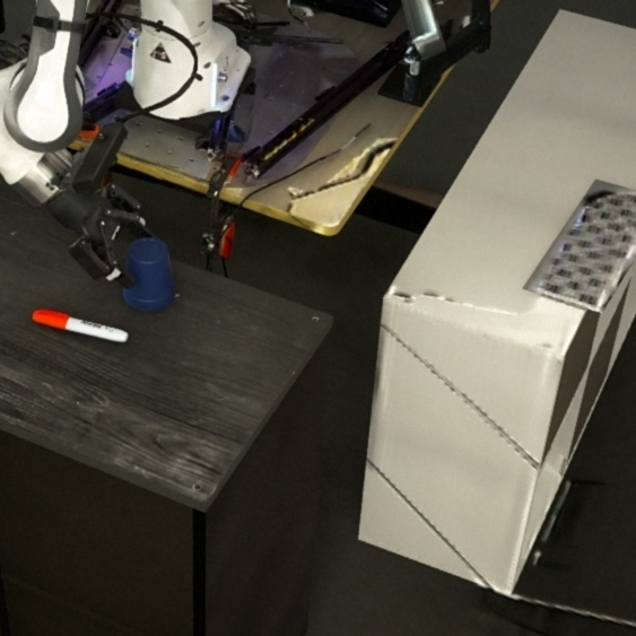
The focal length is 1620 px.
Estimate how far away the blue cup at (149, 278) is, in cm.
230.8
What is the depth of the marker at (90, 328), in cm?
226.3
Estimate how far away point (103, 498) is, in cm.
215.5
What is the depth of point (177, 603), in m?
2.24
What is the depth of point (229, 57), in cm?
263.5
